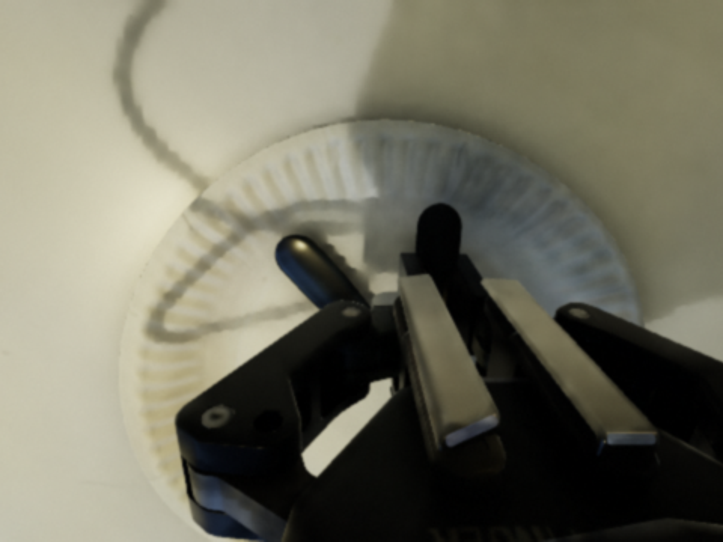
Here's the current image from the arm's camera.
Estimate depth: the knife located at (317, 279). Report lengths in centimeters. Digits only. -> 18
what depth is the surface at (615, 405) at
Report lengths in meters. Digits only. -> 0.08
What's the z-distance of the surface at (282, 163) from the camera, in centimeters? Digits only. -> 17
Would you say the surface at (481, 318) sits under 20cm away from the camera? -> Yes.
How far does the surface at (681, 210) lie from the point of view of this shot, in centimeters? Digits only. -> 19
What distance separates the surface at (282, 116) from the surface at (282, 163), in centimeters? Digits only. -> 2
